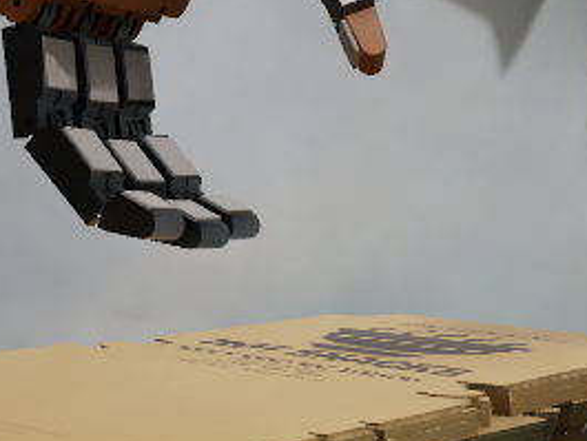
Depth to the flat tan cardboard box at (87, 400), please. 55.6 cm
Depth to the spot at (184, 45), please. 115.6 cm
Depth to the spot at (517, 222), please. 105.2 cm
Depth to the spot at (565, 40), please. 103.6 cm
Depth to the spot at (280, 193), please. 112.5 cm
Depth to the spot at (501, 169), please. 105.6 cm
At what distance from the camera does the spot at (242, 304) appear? 113.9 cm
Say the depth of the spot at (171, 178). 87.1 cm
